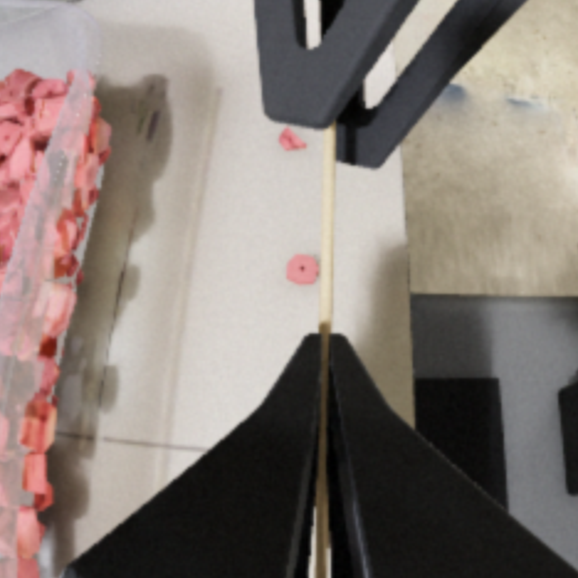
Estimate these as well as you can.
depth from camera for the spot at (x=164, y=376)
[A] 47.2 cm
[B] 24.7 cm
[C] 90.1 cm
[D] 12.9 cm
[B] 24.7 cm
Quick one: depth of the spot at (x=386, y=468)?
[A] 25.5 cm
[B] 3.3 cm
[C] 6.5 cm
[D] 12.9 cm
[C] 6.5 cm
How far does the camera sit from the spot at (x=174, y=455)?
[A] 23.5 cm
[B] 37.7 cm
[A] 23.5 cm
